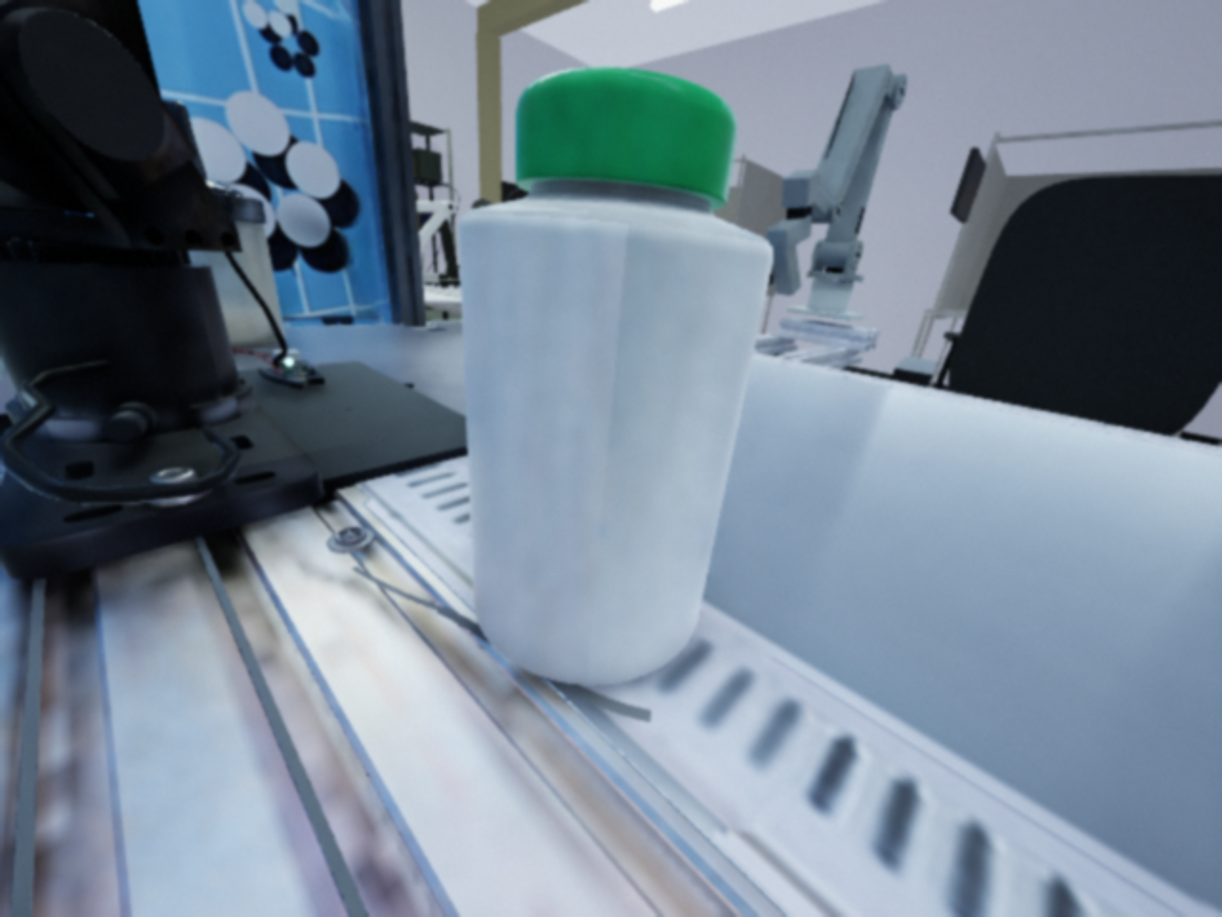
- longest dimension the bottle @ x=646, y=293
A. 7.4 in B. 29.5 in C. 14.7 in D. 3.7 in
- D. 3.7 in
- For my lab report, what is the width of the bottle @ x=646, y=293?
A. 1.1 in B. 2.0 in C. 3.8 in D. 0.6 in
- B. 2.0 in
